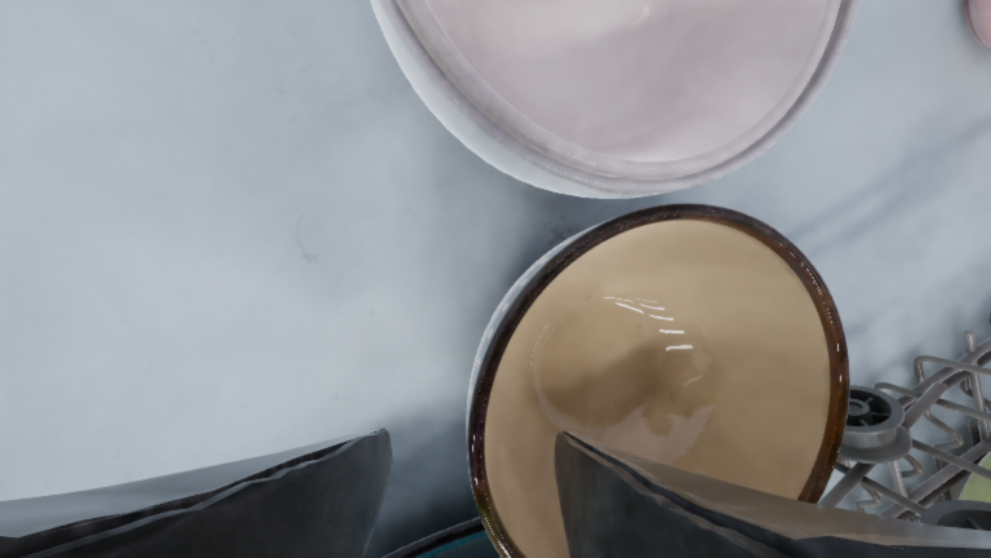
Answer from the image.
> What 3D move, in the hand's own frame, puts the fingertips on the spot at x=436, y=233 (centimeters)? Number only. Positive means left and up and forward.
[1.6, 3.1, 6.2]
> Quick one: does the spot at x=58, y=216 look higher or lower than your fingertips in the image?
Higher.
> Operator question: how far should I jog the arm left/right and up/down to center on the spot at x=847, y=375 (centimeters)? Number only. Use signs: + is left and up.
[-10.7, 0.3]
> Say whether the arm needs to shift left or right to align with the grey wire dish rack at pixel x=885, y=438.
right
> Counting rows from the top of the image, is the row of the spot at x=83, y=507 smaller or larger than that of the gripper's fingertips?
Larger.
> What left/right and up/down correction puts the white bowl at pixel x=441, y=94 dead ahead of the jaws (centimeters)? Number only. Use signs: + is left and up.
[0.5, 7.5]
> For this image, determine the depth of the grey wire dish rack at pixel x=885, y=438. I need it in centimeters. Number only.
13.9
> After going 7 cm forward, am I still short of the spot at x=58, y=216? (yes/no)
No.
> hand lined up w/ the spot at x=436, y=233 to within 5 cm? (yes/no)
Yes.
